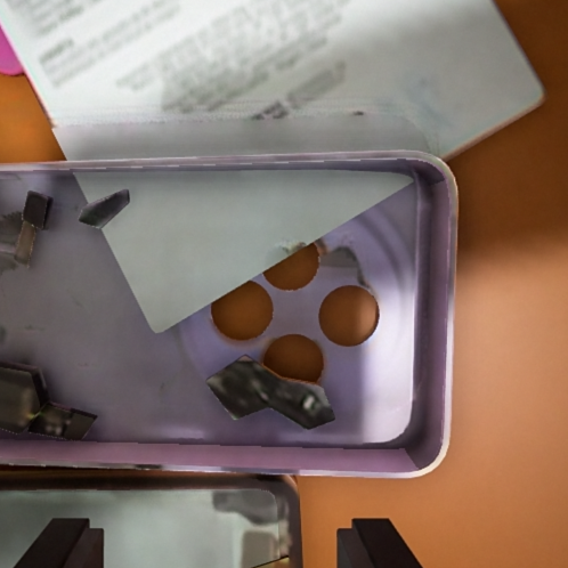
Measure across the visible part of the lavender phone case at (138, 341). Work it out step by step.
True span ≈ 8.8 cm
Edges: (136, 468), (141, 158)
Span in the image = sqrt((141 - 136)^2 + (468 - 158)^2) = 310 px
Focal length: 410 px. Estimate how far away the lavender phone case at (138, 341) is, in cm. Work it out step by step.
Distance from the camera = focal length * true span / span in the image = 410 * 8.8 / 310 = 11.6 cm
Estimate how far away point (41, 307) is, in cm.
12.6
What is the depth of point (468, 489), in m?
0.118
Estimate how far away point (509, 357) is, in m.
0.116
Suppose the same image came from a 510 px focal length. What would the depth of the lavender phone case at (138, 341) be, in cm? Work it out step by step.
Distance from the camera = focal length * true span / span in the image = 510 * 8.8 / 310 = 14.5 cm
